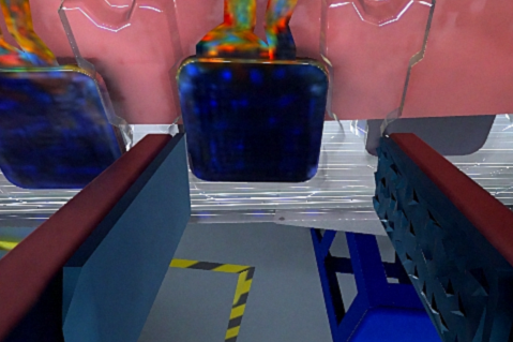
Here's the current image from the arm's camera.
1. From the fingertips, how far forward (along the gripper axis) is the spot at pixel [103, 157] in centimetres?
1.2 centimeters
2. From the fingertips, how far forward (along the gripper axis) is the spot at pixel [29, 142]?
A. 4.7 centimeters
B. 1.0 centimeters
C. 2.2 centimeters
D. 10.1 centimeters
B.
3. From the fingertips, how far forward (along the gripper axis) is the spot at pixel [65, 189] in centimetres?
1.7 centimeters
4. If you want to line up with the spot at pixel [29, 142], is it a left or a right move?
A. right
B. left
B.
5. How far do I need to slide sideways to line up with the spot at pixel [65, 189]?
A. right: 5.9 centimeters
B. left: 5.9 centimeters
B.
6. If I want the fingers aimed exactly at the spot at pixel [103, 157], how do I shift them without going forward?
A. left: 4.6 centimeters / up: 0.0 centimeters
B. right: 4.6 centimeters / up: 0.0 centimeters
A.
